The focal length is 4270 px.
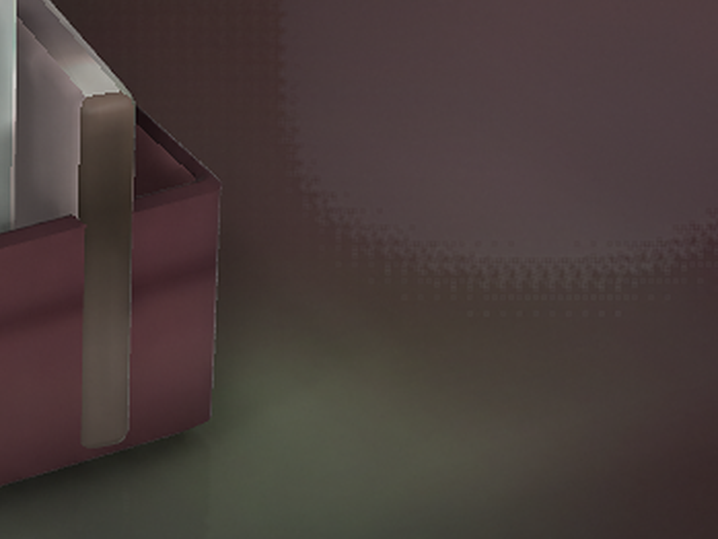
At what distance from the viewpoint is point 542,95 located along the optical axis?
23.70 inches

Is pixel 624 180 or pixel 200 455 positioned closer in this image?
pixel 200 455

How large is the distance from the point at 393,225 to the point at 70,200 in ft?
0.272

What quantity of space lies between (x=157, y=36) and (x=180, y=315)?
0.108 meters

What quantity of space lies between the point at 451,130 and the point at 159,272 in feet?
0.312

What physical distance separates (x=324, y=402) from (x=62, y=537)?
4.4cm

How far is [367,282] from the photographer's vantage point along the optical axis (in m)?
0.557

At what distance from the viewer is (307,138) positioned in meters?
0.588

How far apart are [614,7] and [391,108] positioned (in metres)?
0.047

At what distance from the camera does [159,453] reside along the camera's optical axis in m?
0.521

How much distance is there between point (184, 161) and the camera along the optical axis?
1.672 feet

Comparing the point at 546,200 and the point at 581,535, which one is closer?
the point at 581,535

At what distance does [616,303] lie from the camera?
0.555 meters

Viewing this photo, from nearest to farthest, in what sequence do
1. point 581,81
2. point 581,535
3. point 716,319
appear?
point 581,535 → point 716,319 → point 581,81

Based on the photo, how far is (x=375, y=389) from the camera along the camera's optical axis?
53.5 cm

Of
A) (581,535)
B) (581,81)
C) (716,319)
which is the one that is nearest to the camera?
(581,535)

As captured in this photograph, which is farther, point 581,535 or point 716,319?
point 716,319

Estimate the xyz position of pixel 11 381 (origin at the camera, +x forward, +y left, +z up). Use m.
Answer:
(0.502, 0.041, -0.013)

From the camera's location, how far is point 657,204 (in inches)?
22.73

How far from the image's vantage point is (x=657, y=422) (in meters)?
0.532

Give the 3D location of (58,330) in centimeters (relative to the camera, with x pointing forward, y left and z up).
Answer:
(50.2, 3.5, -0.7)

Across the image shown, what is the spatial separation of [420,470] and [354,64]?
10.2 cm

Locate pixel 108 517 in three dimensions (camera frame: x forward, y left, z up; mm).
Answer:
(509, 30, -30)
